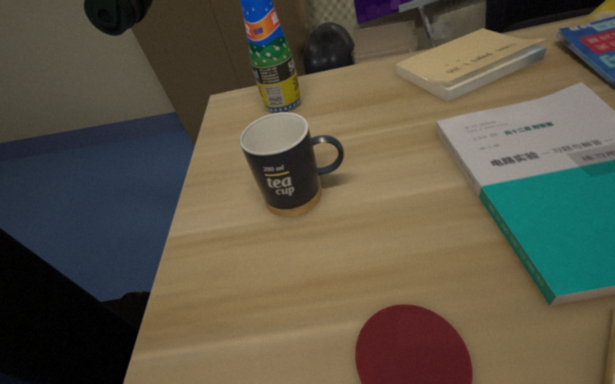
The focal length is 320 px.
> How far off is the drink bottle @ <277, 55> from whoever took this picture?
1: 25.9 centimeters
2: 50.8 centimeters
2: 50.8 centimeters
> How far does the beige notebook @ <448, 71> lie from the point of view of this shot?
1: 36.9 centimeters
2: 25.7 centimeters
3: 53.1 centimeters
3: 53.1 centimeters
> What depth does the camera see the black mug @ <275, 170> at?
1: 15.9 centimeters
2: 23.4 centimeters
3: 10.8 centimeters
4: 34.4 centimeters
4: 34.4 centimeters
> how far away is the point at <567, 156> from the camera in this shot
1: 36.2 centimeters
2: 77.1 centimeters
1: 36.2 centimeters
